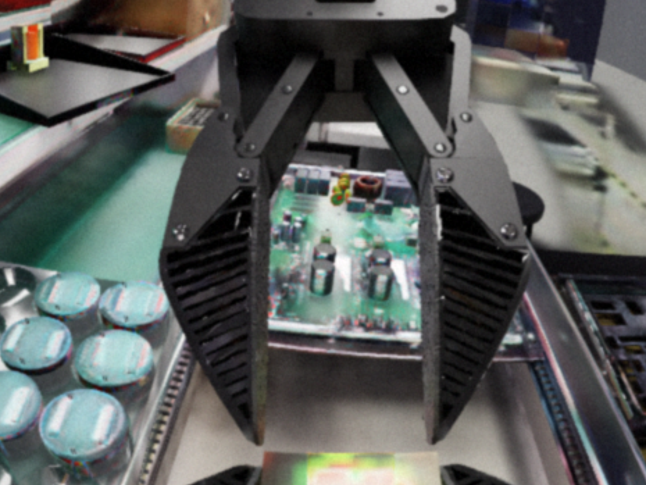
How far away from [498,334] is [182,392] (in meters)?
0.351

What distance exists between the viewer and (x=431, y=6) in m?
0.152

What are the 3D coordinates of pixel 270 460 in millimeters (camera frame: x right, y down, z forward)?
(-10, 41, 87)

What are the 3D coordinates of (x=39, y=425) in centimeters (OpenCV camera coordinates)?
(-18.4, 13.0, 28.1)

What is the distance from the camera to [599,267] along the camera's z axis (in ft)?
2.669

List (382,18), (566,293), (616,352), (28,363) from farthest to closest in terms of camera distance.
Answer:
(566,293)
(616,352)
(28,363)
(382,18)

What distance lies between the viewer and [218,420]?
1.567 ft

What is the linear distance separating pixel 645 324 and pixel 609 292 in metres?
0.086

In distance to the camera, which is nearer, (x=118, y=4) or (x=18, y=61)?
(x=18, y=61)

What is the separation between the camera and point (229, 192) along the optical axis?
137mm

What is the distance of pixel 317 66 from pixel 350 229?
0.472m

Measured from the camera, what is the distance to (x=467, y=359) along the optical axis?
12.0 cm

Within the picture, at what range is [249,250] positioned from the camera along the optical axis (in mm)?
129

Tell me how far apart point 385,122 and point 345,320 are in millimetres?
320

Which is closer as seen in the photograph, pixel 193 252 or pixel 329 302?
pixel 193 252

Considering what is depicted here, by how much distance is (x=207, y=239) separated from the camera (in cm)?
13.1

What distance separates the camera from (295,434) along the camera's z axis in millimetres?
474
